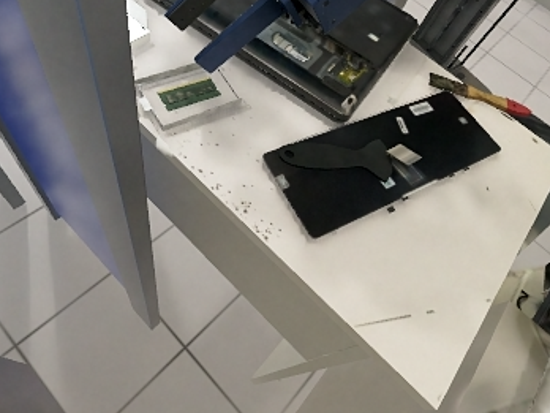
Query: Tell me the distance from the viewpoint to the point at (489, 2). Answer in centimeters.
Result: ~98.5 centimetres
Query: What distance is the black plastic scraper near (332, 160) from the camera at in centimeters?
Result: ~40.9 centimetres
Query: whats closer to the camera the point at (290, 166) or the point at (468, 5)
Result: the point at (290, 166)
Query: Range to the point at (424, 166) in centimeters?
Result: ~44.1 centimetres
